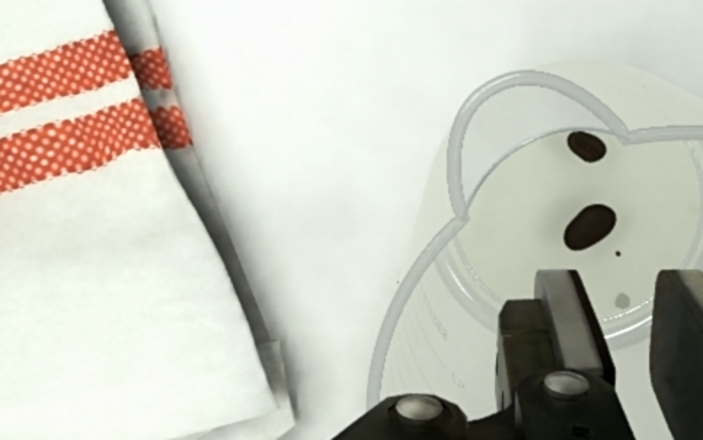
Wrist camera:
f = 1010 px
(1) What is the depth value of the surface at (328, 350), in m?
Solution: Roughly 0.235 m from the viewpoint.
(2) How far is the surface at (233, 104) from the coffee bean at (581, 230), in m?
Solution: Roughly 0.079 m in a straight line.
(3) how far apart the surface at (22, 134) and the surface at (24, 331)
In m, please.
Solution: approx 0.042 m
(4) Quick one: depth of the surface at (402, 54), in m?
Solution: 0.209 m.
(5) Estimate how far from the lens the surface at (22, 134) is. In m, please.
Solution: 0.206 m.
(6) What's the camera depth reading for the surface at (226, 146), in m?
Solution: Estimated at 0.219 m.
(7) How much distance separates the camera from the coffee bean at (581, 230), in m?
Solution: About 0.212 m from the camera.
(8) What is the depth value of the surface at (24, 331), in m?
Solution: It's about 0.217 m away.
